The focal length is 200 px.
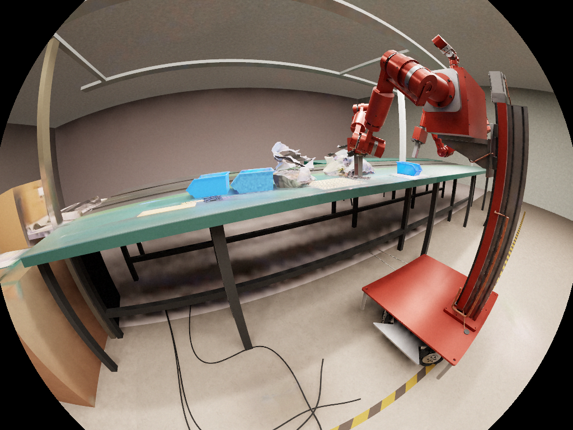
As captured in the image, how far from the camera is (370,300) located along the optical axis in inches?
42.98

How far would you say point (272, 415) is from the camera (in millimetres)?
505

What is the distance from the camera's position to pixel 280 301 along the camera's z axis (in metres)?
1.168

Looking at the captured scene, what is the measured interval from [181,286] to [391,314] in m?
1.357

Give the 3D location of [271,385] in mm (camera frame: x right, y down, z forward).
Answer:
(-62, 717, 642)

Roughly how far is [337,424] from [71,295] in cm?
133.0

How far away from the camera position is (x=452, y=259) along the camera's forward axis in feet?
4.354

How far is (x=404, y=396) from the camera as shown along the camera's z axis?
486mm

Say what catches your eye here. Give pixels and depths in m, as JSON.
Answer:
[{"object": "blue plastic bin", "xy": [409, 169], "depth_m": 0.991}]

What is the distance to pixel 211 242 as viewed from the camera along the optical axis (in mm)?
1521

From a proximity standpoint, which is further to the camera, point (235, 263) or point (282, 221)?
point (282, 221)

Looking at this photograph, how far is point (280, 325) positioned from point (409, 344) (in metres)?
0.662

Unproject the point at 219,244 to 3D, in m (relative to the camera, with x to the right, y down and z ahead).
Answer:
(-0.219, 0.097, 0.629)

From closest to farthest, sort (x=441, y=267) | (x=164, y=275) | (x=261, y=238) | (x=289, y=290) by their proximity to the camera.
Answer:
(x=441, y=267) < (x=289, y=290) < (x=164, y=275) < (x=261, y=238)

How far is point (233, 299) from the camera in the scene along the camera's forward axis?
71.1cm

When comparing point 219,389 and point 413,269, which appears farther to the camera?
point 413,269

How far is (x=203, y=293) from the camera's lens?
3.105ft

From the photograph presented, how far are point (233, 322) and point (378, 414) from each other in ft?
2.860
